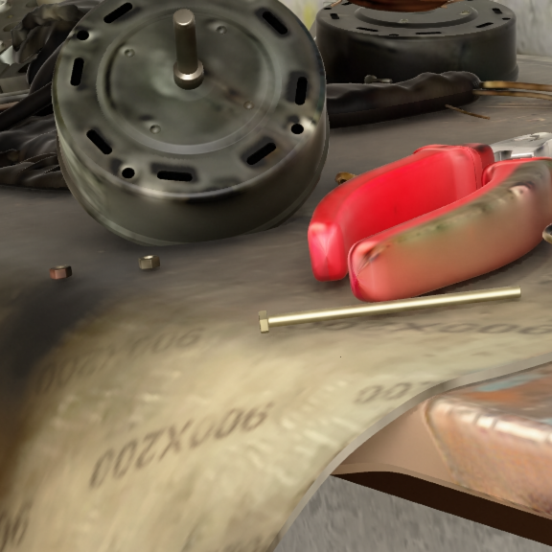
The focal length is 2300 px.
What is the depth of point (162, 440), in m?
0.627
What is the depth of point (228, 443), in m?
0.600
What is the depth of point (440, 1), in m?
0.856
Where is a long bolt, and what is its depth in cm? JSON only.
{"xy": [488, 296], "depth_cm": 63.9}
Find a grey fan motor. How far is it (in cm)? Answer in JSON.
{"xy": [191, 113], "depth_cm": 76.3}
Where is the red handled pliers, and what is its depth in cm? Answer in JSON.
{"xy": [508, 194], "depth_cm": 67.9}
